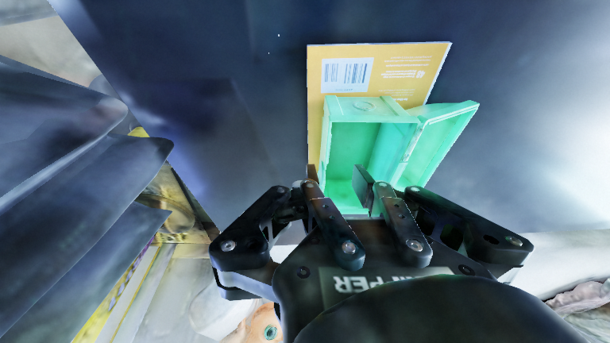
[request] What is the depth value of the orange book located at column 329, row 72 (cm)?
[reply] about 19.2 centimeters
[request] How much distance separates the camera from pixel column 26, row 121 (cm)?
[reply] about 10.4 centimeters
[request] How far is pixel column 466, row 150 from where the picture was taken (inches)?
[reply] about 10.8 inches
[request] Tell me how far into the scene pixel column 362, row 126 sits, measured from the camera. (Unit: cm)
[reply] about 22.9 centimeters
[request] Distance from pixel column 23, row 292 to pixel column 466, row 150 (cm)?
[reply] about 42.1 centimeters
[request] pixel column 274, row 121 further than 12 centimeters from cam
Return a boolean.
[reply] true
